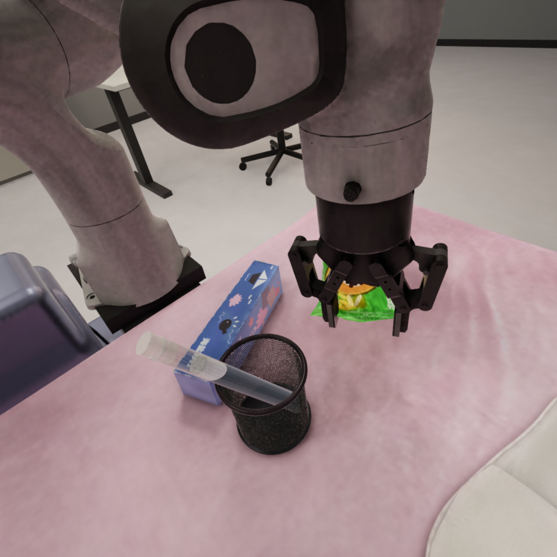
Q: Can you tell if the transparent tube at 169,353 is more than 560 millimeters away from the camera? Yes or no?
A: no
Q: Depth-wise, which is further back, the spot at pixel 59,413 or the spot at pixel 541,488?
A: the spot at pixel 59,413
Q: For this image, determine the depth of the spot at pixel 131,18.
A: 159 millimeters
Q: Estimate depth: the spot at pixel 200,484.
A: 363 millimeters
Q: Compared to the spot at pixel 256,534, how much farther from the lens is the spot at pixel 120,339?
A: 205 millimeters
